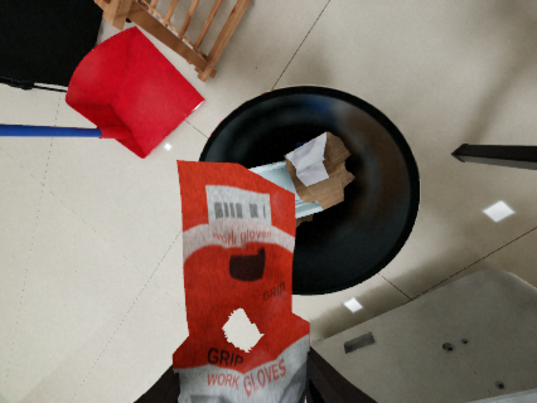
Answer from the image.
wrist camera: gripper needs up or down to point at the torn cardboard at (315,160)? Tell me briefly. Answer: Should be up.
How big is the gap between the gripper tips and the wooden rack at (120,14) in millimeters? Tell me briefly. Answer: About 378 millimeters straight-line.
After a 600 millimeters push forward along its pointing axis, is the end effector still shy of the torn cardboard at (315,160)? Answer: no
In this picture, the torn cardboard at (315,160) is left of the gripper or right? Tell me briefly. Answer: From what I can see, right.
